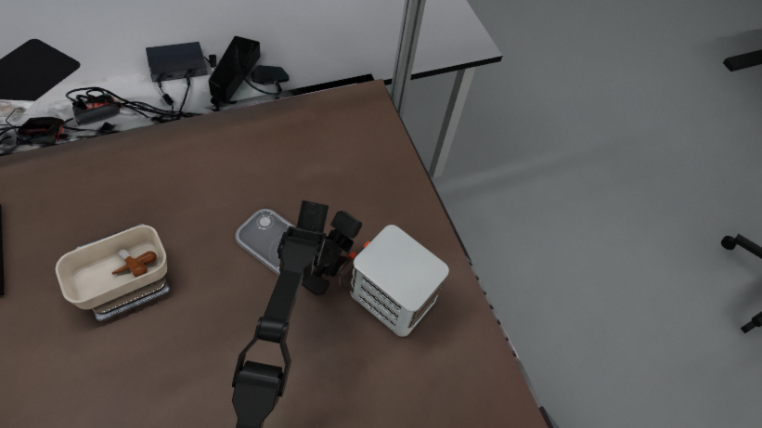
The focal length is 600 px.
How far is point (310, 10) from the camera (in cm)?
190.5
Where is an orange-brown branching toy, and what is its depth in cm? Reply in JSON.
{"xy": [140, 267], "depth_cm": 125.8}
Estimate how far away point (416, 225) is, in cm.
149.2
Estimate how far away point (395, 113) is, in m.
1.69
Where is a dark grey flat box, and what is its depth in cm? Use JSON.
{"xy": [159, 64], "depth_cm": 164.7}
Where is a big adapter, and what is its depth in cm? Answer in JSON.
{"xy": [227, 71], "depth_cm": 162.6}
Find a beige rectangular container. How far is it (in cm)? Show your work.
Pixel: (96, 262)
Edge pixels: (101, 240), (122, 295)
Size in pixels = sqrt((122 - 101)**2 + (295 - 240)**2) = 59 px
Physical size ~ 12.4 cm
Depth = focal length * physical size / size in pixels = 600 * 12.4 / 59 = 126.1 cm
